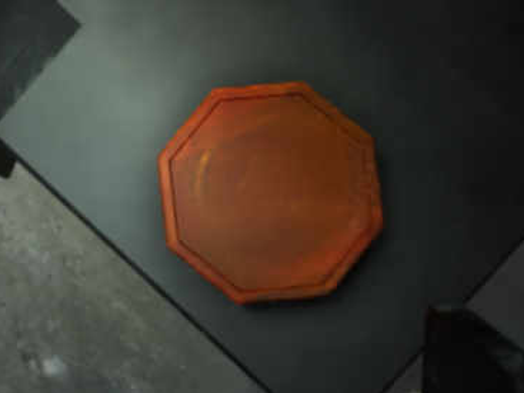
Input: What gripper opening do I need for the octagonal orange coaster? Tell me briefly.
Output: The octagonal orange coaster: about 6.4 cm.
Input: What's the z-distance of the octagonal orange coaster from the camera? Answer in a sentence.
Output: The depth is 22.9 cm.
